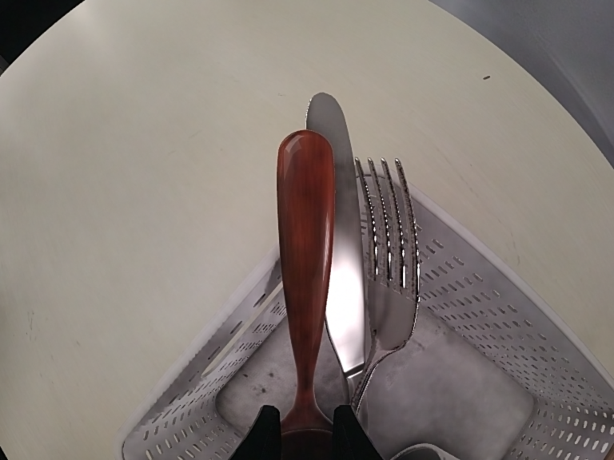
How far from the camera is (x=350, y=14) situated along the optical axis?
0.803ft

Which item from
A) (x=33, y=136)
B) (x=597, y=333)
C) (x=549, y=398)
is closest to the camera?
(x=549, y=398)

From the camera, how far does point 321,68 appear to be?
221 mm

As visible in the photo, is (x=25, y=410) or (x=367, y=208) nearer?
(x=367, y=208)

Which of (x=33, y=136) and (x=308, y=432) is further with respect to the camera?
(x=33, y=136)

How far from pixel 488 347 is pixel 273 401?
0.429 ft

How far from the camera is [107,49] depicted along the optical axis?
0.243m

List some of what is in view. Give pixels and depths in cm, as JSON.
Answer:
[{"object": "reddish-brown utensil", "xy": [316, 199], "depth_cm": 7.8}, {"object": "silver fork", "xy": [386, 319], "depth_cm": 10.0}]

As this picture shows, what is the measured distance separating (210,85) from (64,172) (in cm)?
15.4

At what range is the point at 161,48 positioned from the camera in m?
0.236

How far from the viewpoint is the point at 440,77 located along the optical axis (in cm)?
22.1

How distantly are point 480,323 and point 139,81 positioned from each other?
323mm

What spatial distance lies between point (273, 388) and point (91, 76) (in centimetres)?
34.6

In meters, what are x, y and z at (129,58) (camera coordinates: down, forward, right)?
(-0.180, 0.234, -0.187)

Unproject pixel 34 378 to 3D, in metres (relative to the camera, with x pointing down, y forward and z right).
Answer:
(0.124, 0.148, -0.227)

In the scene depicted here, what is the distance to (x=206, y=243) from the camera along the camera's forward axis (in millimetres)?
181

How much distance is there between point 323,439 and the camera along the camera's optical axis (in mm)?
138

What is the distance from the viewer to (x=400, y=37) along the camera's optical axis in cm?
23.5
